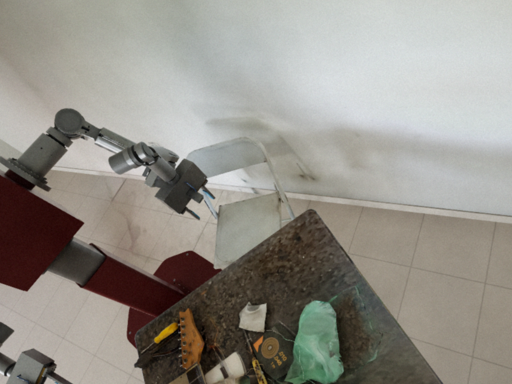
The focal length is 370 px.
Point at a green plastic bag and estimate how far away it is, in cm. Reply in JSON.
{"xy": [312, 320], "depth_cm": 99.7}
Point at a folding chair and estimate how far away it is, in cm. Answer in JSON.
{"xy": [236, 230], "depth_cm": 175.9}
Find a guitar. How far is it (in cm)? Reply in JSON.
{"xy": [189, 341], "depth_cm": 111.3}
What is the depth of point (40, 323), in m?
2.507
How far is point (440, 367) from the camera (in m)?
1.551
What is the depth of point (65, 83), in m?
1.952
